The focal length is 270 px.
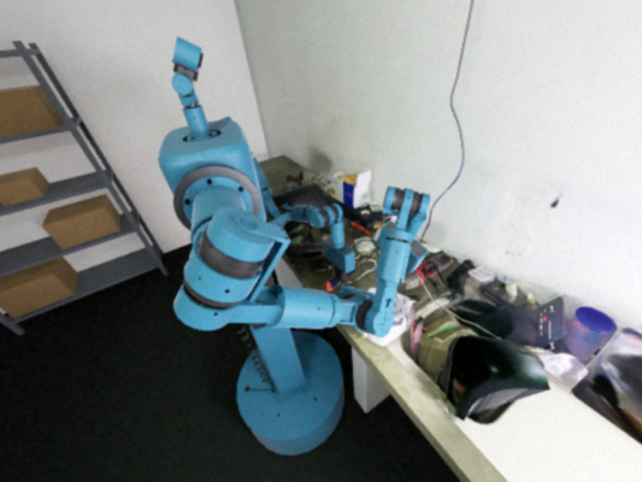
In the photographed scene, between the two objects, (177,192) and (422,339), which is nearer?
(177,192)

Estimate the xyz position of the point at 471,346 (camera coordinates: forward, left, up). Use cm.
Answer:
(76.7, -44.0, -30.7)

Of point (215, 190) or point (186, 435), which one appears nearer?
point (215, 190)

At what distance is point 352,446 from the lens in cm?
139.0

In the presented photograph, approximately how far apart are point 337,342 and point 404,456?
711 millimetres

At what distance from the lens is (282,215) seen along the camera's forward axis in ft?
3.587

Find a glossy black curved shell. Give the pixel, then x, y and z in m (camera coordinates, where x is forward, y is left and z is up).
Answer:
[479,366], at (0.732, -0.444, -0.350)

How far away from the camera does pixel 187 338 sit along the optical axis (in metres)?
2.025

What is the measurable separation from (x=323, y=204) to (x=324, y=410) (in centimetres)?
109.9

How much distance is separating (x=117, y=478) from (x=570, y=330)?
2.129 metres

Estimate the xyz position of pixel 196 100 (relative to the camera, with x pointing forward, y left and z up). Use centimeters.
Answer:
(61.1, 27.9, 31.7)

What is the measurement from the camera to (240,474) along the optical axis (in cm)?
135.4

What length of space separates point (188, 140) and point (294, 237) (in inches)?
34.89

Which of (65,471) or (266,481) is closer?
(266,481)

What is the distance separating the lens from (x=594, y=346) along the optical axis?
76.9 centimetres

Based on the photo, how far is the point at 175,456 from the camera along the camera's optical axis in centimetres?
144.6

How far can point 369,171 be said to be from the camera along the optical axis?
1.490 metres

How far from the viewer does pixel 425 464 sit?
51.18 inches
